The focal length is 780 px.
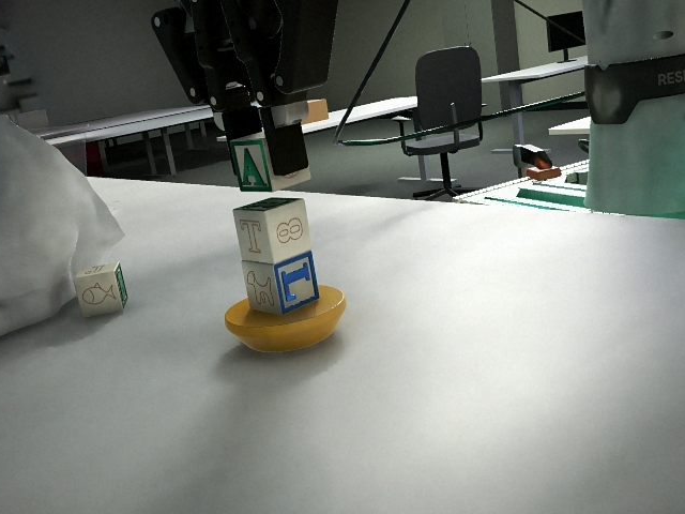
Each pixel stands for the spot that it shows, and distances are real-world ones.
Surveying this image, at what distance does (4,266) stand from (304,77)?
279mm

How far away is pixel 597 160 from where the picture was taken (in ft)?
2.517

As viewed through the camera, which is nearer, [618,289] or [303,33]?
[303,33]

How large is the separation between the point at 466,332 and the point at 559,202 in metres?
0.537

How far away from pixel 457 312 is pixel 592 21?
40.9 cm

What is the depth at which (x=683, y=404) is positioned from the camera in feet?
1.036

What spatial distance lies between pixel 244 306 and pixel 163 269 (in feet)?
0.758

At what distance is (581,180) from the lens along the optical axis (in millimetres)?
1014

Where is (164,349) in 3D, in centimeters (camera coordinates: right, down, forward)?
(-10.9, 5.7, 47.2)

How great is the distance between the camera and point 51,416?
1.313 feet

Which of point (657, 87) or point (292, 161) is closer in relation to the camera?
point (292, 161)

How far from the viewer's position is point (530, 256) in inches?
21.37

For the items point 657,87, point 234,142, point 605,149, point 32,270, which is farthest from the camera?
point 605,149

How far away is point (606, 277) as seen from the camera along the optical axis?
0.476m

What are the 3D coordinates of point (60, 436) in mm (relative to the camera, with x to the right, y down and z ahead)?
(-137, 87, 375)

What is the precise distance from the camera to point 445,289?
0.501 m

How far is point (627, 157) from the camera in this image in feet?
2.411
